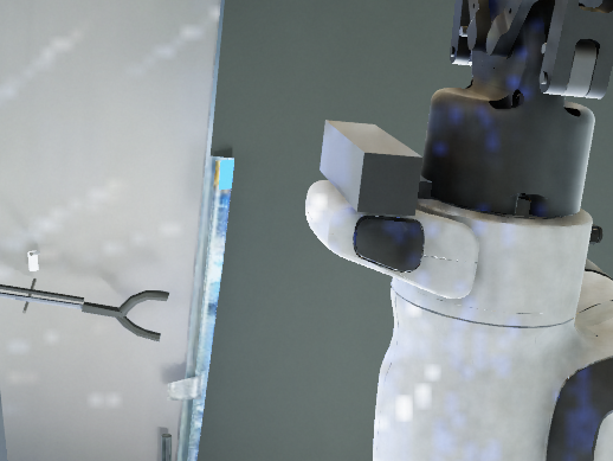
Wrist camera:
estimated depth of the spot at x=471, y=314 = 46.1 centimetres
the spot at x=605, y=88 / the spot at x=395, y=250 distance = 11.1 centimetres
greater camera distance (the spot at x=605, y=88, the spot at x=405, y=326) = The spot at x=405, y=326
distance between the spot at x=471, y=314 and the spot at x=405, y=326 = 3.9 centimetres
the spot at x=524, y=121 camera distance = 44.6 centimetres
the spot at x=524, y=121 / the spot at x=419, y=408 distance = 13.8 centimetres
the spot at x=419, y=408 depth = 48.0 centimetres
